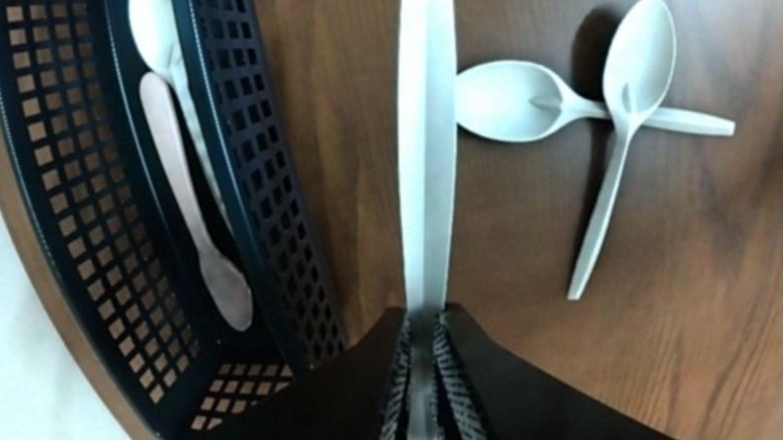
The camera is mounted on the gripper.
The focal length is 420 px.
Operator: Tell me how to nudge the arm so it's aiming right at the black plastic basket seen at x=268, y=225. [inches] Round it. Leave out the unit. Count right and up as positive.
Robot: [-2, +0]
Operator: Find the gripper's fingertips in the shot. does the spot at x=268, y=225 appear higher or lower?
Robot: Higher
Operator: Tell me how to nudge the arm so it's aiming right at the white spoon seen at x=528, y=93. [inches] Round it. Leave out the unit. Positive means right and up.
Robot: [+2, +2]
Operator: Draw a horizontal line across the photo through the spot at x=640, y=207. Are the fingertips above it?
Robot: No
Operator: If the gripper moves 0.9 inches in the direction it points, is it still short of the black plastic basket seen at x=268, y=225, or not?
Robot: Yes
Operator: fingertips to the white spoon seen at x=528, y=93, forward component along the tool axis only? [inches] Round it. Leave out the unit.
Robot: 4
